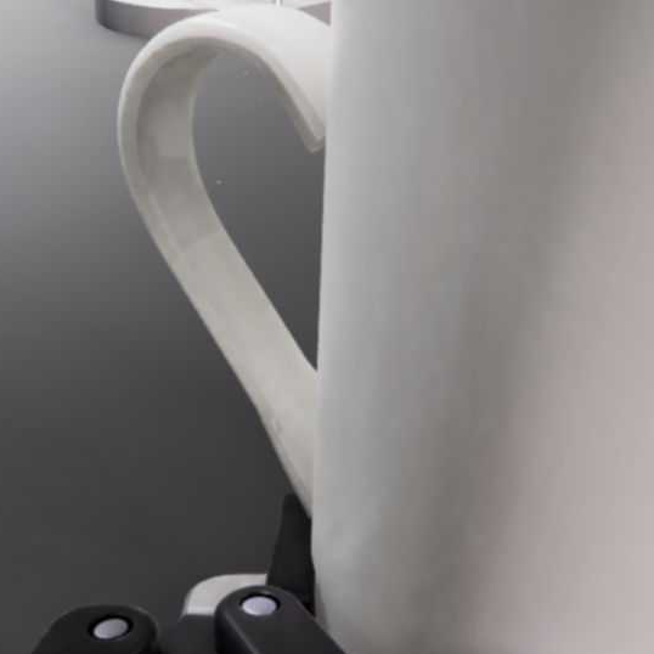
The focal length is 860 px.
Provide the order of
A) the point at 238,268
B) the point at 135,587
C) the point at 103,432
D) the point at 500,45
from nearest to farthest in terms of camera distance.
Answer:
the point at 500,45 < the point at 238,268 < the point at 135,587 < the point at 103,432

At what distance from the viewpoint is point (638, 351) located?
6.9 centimetres

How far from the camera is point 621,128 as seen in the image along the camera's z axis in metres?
0.061

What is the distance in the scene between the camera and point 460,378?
0.266ft

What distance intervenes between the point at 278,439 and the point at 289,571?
2.4 centimetres

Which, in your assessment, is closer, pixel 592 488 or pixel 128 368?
pixel 592 488

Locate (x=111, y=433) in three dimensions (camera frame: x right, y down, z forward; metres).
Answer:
(-0.054, 0.027, 0.216)

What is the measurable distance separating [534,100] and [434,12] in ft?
0.037

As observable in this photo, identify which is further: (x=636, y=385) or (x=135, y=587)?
(x=135, y=587)

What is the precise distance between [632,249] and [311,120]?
0.055m

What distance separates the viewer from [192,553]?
0.184 m

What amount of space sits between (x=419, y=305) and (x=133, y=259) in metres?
0.226

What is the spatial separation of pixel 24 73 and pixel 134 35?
0.315 ft

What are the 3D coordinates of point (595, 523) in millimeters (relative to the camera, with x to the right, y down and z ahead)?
(25, 18, 80)

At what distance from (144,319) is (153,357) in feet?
0.071

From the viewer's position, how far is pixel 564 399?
0.245 ft

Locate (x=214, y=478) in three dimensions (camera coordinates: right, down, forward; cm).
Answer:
(-2.7, 3.6, 20.4)

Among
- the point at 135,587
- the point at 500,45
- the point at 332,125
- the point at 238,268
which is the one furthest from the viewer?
the point at 135,587

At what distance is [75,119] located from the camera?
0.411m

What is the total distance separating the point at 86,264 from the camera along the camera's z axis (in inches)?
11.42

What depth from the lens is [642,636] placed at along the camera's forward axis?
0.087 m

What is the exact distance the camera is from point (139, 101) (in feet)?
0.419

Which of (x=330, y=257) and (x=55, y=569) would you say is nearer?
(x=330, y=257)
